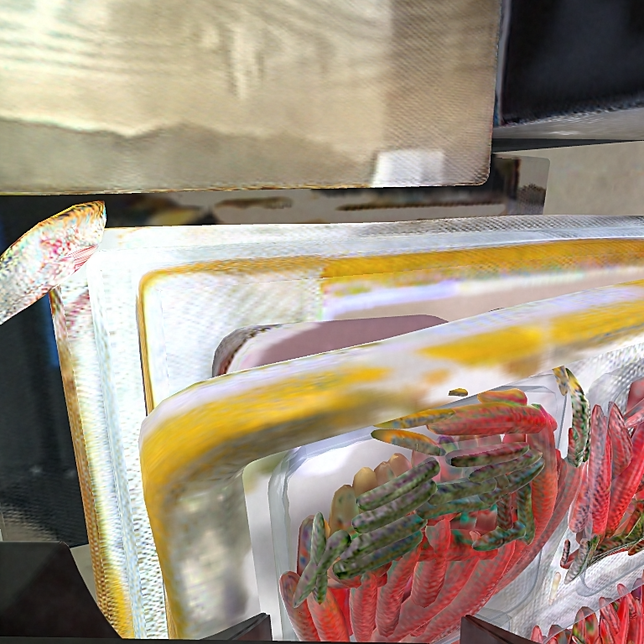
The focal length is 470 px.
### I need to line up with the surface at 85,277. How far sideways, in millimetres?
left by 156 millimetres

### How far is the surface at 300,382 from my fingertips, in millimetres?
about 75 millimetres

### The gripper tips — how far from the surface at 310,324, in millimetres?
about 117 millimetres

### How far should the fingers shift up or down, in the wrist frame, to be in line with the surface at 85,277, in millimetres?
up by 71 millimetres

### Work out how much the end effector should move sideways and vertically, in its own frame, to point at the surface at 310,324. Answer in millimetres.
left by 23 millimetres and up by 64 millimetres

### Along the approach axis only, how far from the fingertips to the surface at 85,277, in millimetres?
about 152 millimetres

